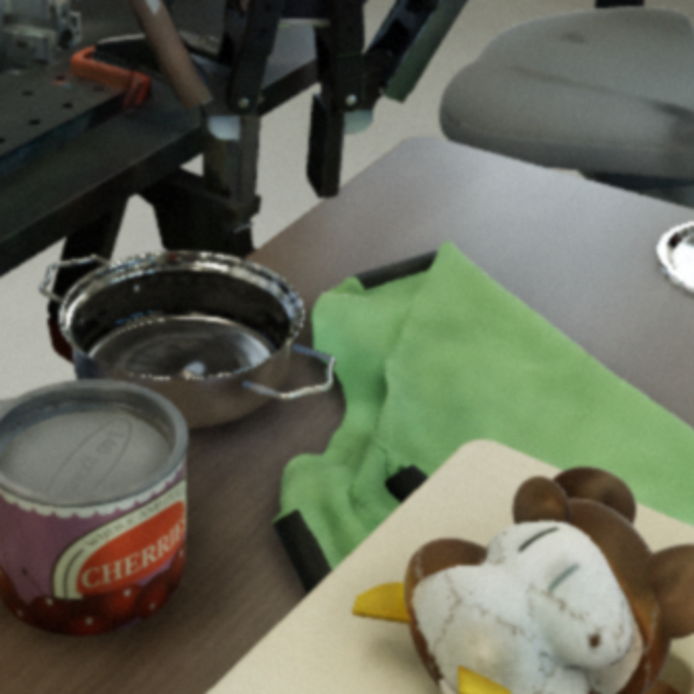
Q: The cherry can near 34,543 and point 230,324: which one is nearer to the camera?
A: the cherry can near 34,543
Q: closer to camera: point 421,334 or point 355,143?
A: point 421,334
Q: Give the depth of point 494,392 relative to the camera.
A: 0.543 meters
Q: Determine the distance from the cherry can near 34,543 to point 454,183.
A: 0.384 meters
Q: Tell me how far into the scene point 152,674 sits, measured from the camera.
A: 0.419 meters
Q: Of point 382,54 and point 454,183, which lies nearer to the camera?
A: point 382,54
